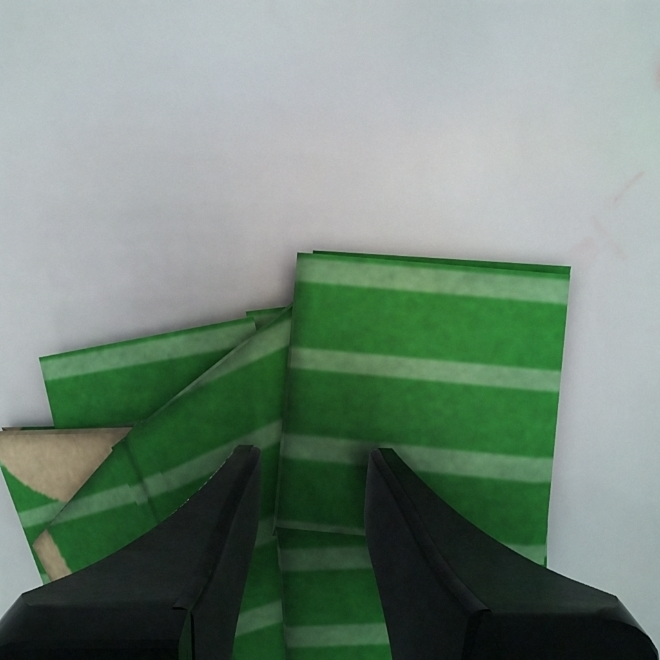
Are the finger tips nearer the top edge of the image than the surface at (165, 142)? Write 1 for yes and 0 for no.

0.

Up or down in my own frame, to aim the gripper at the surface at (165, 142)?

Shift up.

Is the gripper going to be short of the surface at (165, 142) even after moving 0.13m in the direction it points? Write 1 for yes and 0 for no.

0

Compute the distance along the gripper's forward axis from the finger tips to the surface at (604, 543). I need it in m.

Approximately 0.017m.

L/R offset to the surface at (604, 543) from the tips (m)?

My estimate is 0.100m right.

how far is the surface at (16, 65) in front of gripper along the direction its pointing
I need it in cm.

8.2cm.

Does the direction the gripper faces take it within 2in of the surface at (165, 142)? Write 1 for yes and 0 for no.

0

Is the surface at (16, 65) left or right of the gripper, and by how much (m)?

0.106m left, roughly.

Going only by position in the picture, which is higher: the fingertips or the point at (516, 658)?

In the picture, the fingertips appear higher than the point at (516, 658).

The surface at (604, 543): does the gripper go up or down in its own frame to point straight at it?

It's down.

